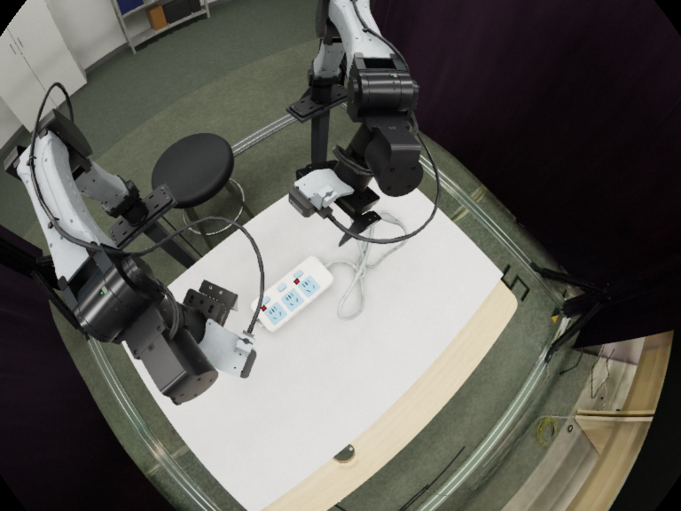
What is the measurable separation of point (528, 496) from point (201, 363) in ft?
5.914

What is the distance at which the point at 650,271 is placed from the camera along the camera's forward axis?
67.2 cm

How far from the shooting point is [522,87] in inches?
35.78

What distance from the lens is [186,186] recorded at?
2.749ft

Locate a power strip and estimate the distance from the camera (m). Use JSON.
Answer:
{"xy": [304, 284], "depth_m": 0.539}

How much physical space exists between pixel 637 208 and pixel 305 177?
1522 millimetres

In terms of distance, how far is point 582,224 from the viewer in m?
1.096

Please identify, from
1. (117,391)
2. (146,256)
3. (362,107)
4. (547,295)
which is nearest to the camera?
(362,107)

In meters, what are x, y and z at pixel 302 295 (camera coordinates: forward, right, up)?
(0.531, -0.073, -0.078)

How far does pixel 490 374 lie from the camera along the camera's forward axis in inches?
44.37

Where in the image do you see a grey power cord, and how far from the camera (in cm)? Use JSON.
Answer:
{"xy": [358, 274], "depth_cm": 45.1}

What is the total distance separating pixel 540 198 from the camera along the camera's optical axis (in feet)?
3.982

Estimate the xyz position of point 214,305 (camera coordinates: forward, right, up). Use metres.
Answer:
(0.349, -0.172, -0.068)

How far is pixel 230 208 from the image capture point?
1.332 metres

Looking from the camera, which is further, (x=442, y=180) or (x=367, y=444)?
(x=442, y=180)

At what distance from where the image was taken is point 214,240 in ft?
4.140

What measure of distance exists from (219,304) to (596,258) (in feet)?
5.880

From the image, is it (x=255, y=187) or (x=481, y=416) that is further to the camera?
(x=255, y=187)

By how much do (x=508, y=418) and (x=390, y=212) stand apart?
3.972ft
